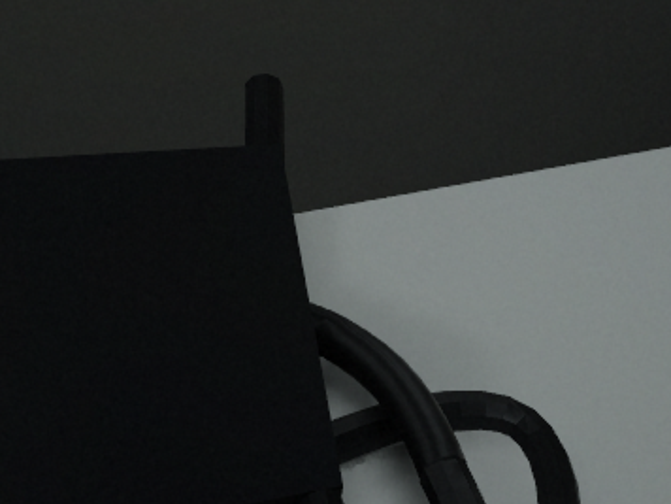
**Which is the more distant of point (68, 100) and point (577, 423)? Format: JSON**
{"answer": "point (68, 100)"}

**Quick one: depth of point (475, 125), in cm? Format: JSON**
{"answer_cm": 166.7}

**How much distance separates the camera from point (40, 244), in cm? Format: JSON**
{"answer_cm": 37.7}

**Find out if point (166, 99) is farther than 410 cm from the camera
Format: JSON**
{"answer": false}

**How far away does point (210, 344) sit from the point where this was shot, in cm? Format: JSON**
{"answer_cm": 36.3}

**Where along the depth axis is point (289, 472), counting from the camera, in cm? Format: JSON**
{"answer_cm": 34.4}

